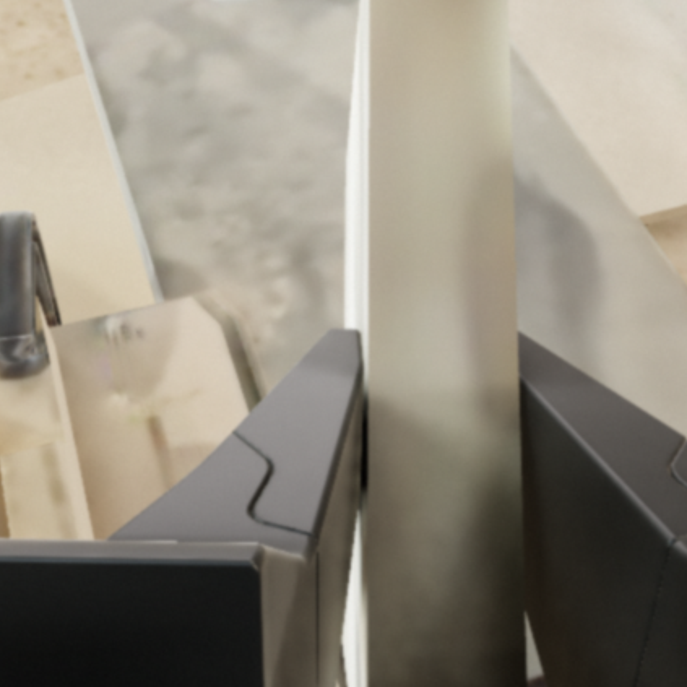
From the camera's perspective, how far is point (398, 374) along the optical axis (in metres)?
0.10

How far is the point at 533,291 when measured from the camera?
578 millimetres

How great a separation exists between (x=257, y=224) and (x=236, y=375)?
12.8 centimetres

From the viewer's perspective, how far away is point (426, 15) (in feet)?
0.33

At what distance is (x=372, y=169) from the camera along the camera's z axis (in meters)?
0.10

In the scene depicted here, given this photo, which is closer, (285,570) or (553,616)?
(285,570)

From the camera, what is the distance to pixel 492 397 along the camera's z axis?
95 millimetres

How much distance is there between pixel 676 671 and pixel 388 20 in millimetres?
72

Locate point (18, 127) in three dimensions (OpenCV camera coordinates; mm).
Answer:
(-642, -427, 1696)

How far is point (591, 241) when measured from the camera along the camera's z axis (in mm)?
605

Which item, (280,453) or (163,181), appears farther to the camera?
(163,181)

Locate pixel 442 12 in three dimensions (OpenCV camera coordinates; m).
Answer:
(0.011, -0.038, 0.100)

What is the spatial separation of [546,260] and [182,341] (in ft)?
0.81

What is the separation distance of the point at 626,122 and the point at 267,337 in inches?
59.18

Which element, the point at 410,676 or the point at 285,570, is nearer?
the point at 285,570

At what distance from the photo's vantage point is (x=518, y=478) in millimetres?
94

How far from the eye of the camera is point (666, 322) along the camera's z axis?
575 mm
